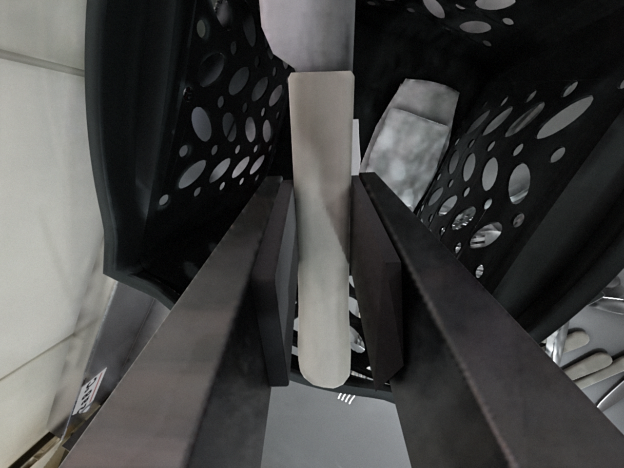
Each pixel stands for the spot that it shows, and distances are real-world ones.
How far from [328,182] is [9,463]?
0.678 m

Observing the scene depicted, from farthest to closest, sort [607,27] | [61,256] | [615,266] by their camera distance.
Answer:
[61,256] → [607,27] → [615,266]

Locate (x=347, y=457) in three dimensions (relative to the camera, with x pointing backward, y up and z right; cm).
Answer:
(-45.6, -36.9, 5.8)

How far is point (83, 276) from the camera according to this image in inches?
11.91

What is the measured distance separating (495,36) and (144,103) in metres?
0.255

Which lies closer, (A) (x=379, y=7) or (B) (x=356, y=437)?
(A) (x=379, y=7)

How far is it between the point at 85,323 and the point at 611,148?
1.594 feet

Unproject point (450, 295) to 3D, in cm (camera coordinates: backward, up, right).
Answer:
(-2.9, -0.7, 1.5)

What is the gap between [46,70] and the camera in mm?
161

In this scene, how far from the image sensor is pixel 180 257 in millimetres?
214

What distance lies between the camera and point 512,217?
0.150 m

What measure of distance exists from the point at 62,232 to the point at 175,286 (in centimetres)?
14.0

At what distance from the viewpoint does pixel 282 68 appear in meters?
0.257

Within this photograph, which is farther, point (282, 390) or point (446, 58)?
point (282, 390)

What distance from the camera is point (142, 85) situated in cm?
14.6

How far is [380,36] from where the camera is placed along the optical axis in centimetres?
26.6

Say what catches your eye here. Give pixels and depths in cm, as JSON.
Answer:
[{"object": "beige handled knife", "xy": [321, 208], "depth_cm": 6.7}, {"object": "beige handled utensil", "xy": [584, 380], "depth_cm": 32.6}]

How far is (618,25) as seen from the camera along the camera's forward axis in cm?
13.2
